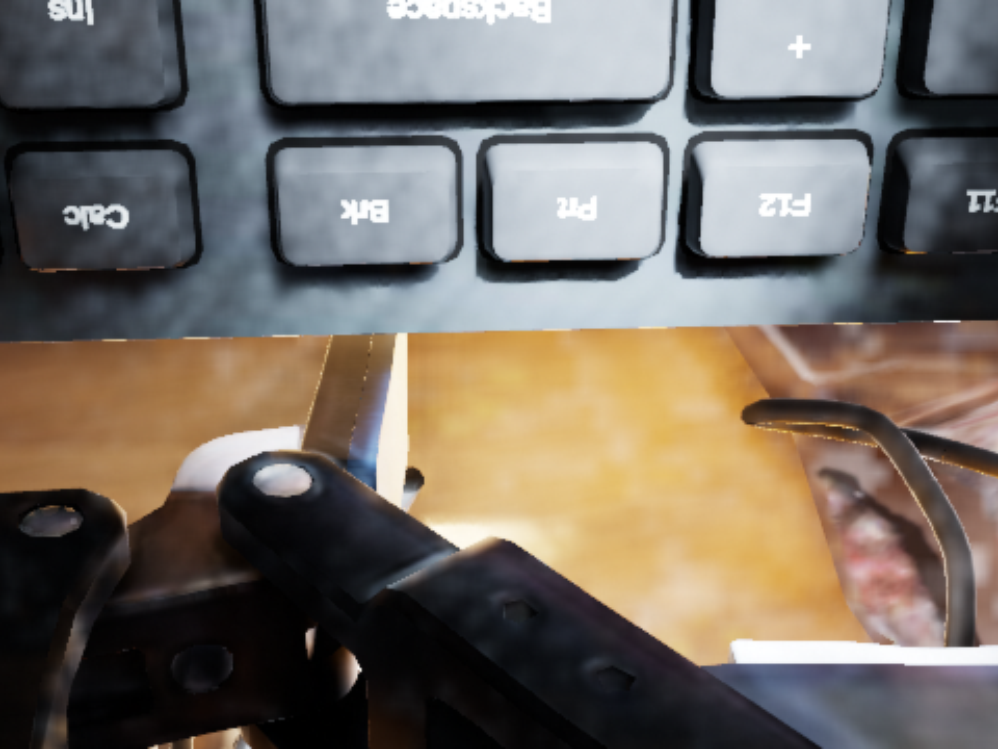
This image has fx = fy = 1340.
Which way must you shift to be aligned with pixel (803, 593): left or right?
right

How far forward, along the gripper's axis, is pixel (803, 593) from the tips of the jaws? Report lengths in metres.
0.01

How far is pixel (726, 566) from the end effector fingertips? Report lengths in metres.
0.04

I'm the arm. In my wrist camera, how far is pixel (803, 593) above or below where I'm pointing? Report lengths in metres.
down: 0.05

